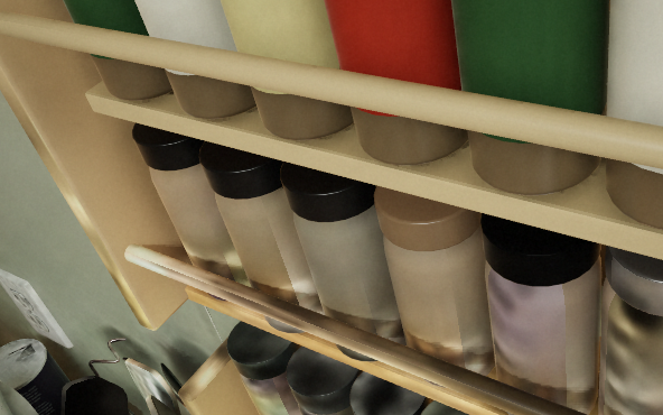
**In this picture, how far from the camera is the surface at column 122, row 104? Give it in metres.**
0.347 m

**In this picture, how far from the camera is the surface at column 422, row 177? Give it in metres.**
0.256 m

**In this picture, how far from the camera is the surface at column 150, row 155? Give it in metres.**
0.362 m

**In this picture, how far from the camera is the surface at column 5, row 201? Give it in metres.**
0.736 m

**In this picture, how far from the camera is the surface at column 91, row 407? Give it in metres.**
0.720 m

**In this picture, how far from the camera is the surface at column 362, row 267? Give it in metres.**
0.323 m

